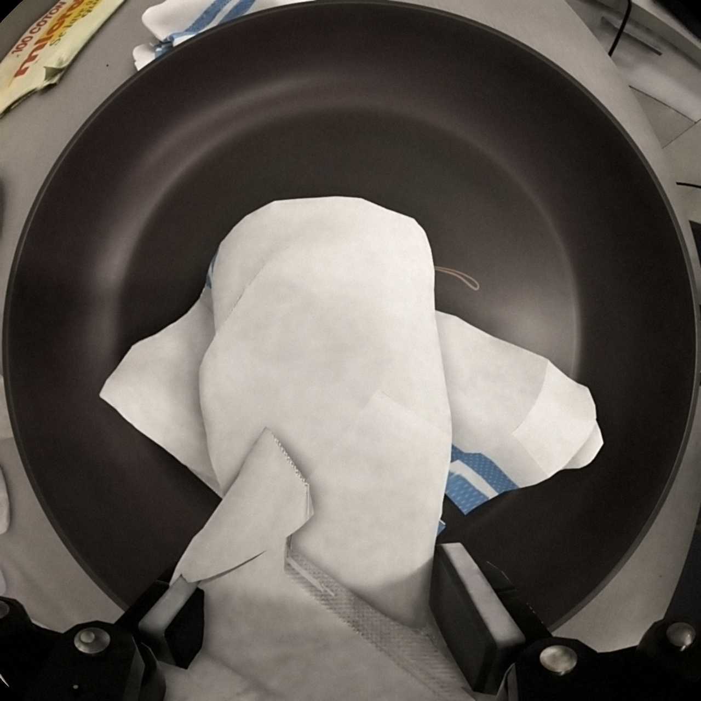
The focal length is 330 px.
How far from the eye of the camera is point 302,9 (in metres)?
0.098

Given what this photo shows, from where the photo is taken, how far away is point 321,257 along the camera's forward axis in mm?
80

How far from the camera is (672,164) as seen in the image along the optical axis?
62.6cm

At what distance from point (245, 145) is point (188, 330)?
10.3cm

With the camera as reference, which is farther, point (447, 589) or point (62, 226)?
point (62, 226)

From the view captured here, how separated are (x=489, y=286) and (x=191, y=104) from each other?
18.0cm

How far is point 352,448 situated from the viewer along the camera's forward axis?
2.55 inches

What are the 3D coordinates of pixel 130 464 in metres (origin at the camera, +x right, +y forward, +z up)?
(-0.108, 0.131, -0.056)

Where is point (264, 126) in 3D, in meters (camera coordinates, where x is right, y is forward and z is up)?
(-0.047, 0.147, 0.122)

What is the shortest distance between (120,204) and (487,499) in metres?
0.223

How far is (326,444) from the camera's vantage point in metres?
0.065

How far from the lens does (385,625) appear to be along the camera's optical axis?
43 mm

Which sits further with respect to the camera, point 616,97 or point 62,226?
point 616,97

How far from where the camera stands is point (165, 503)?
0.132 meters

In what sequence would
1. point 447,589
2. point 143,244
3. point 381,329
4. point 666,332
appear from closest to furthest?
point 447,589 < point 381,329 < point 666,332 < point 143,244

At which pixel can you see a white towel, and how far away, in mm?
[334,305], 76 mm

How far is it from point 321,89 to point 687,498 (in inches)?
14.55

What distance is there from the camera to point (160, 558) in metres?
0.113
